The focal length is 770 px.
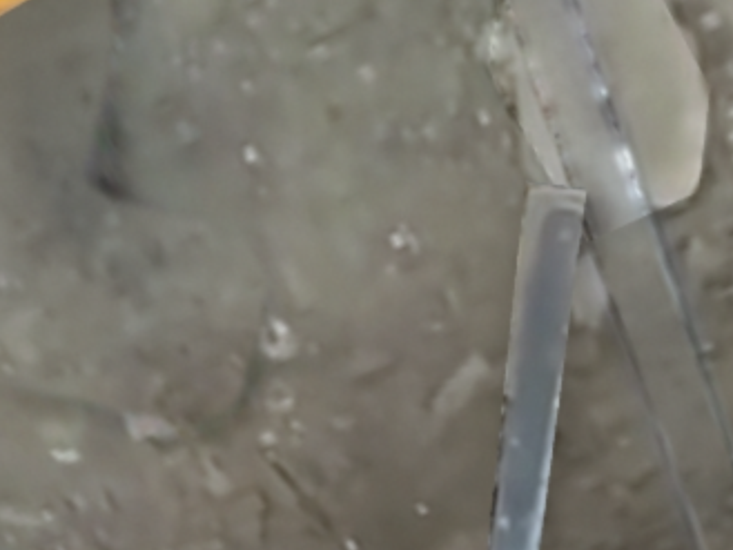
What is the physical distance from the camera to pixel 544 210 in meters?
0.14

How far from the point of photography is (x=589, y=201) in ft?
0.47

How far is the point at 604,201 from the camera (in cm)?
14.1

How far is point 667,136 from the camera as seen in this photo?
13.5 centimetres

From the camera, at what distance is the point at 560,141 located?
141mm

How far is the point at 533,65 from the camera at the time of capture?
13.9 centimetres

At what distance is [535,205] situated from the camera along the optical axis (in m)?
0.14

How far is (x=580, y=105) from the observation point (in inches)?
5.44

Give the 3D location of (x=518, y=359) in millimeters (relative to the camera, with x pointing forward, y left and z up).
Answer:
(152, -31, -17)

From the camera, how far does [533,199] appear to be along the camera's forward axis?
5.62 inches

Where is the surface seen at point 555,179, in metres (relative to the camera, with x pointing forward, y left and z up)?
(0.142, -0.037, 0.018)

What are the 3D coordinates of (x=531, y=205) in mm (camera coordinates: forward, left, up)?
(143, -32, 13)
